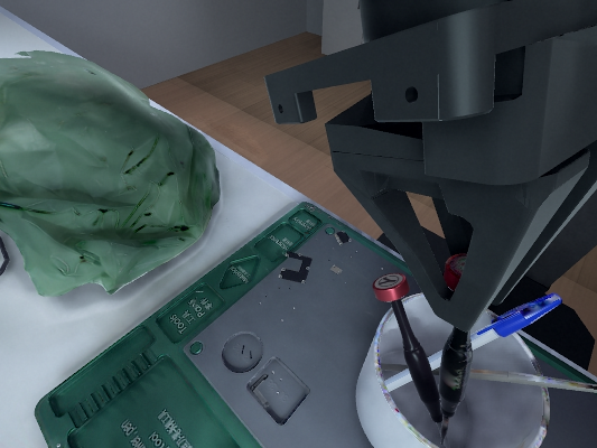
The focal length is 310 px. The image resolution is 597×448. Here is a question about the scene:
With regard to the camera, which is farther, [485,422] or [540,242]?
[485,422]

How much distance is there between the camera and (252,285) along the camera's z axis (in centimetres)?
29.0

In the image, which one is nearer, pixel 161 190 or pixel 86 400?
pixel 86 400

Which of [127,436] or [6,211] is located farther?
[6,211]

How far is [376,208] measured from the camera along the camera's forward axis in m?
0.11

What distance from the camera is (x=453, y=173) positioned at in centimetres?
6.0

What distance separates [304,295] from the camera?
278 millimetres

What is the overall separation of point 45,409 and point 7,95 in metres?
0.30

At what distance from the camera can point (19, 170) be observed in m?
0.30

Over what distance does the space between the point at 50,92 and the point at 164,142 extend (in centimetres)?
11.7

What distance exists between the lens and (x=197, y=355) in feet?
0.80

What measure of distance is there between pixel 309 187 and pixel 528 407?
1421 millimetres

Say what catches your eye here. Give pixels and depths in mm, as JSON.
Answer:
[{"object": "green plastic bag", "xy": [33, 118], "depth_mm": 294}, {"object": "blue white pen", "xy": [510, 324], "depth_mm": 159}]

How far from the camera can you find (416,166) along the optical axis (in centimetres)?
7.7

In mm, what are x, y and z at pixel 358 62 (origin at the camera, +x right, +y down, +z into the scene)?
(11, -29, 54)

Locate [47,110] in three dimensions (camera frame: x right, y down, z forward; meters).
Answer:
(-0.240, -0.109, 0.298)

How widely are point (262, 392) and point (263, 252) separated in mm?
133

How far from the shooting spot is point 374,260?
0.993ft
